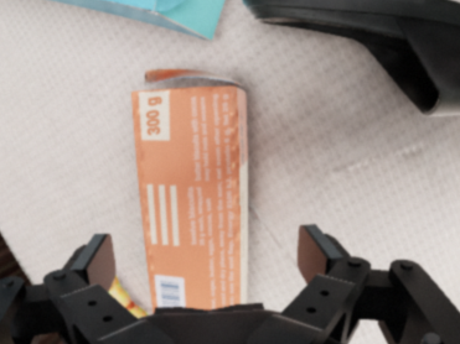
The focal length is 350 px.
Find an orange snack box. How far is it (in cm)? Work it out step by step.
Pixel: (202, 214)
Endpoints: (140, 202), (247, 194)
Apparent size = √((247 - 140)² + (202 - 194)²) = 107 px
Actual size ≈ 8.9 cm
Depth = focal length · actual size / apparent size = 350 · 8.9 / 107 = 29.1 cm
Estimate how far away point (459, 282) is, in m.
0.271
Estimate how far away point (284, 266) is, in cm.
31.7
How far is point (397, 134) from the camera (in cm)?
25.7
